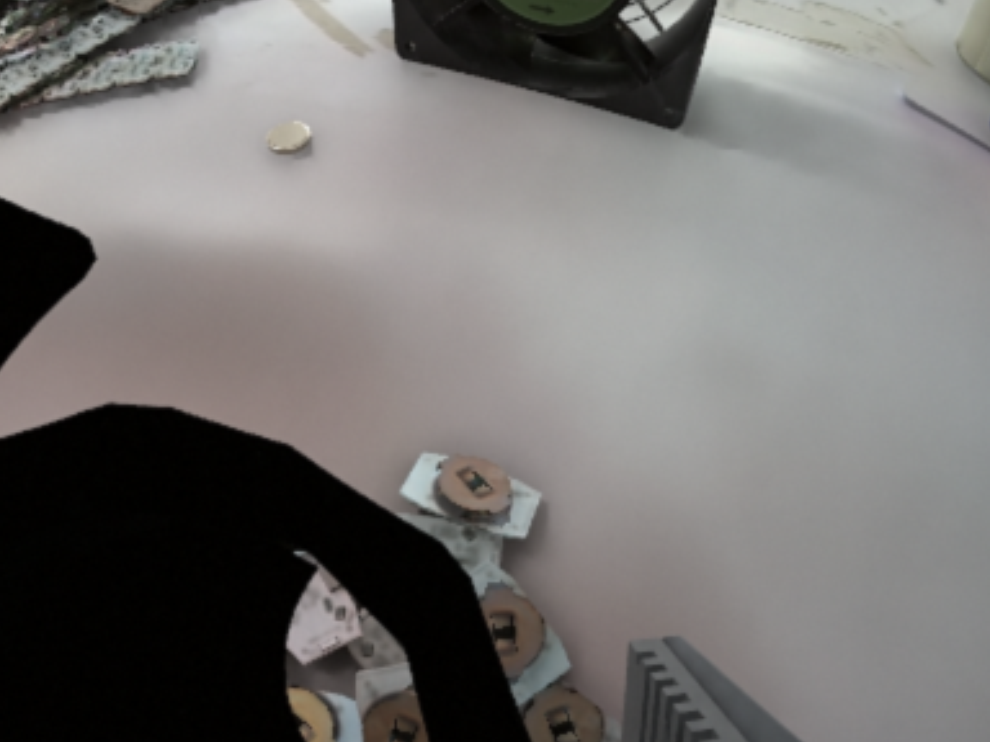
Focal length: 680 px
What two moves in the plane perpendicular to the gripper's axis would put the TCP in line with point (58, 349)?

114 millimetres left; 50 millimetres up

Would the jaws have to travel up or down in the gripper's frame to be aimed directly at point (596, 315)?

up

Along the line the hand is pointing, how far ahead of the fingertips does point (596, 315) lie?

114 millimetres

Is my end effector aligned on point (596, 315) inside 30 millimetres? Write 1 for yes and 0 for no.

0

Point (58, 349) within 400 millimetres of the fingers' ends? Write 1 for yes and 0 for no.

1

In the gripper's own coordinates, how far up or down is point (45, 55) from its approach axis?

188 millimetres up

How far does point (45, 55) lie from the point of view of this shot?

269 millimetres

